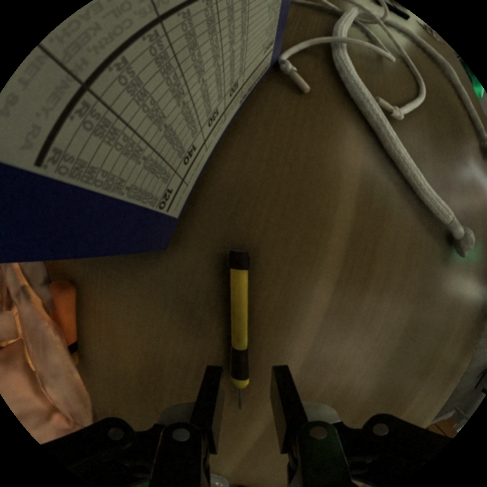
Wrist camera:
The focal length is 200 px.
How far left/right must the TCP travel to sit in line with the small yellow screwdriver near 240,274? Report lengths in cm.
left 0.4
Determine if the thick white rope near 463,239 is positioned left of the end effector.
no
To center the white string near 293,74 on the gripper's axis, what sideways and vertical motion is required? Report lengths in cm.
right 3.1, then up 17.7
